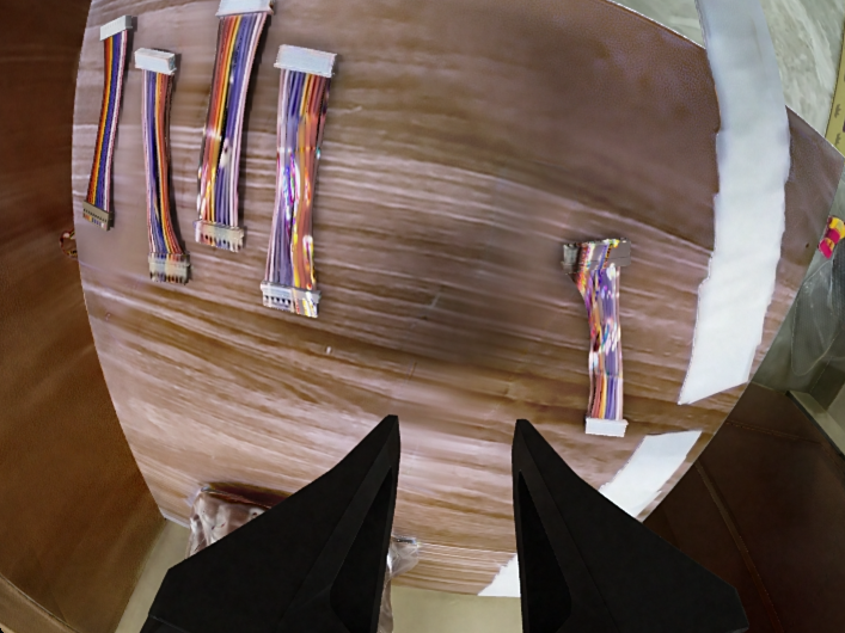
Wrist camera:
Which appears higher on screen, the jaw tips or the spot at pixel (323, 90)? the spot at pixel (323, 90)
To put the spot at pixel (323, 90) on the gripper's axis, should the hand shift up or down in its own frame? up
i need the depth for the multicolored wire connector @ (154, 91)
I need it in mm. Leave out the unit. 112
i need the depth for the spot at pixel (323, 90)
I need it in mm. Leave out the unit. 119
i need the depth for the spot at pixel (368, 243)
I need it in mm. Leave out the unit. 148
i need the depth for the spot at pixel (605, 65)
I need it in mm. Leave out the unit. 116
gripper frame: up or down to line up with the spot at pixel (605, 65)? up
